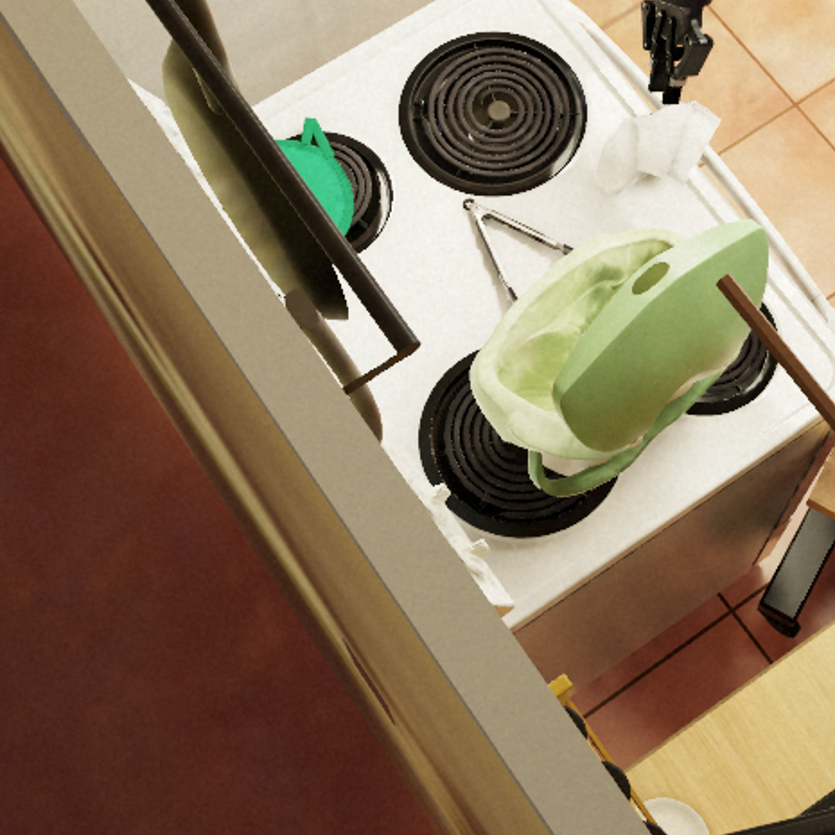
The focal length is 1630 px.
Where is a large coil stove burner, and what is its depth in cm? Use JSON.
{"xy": [503, 108], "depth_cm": 212.0}
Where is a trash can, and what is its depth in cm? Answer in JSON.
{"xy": [595, 390], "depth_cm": 157.2}
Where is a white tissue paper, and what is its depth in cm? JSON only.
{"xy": [629, 158], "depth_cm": 209.8}
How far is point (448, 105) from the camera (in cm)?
212.2
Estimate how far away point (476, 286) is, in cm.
203.6
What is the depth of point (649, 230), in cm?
182.9
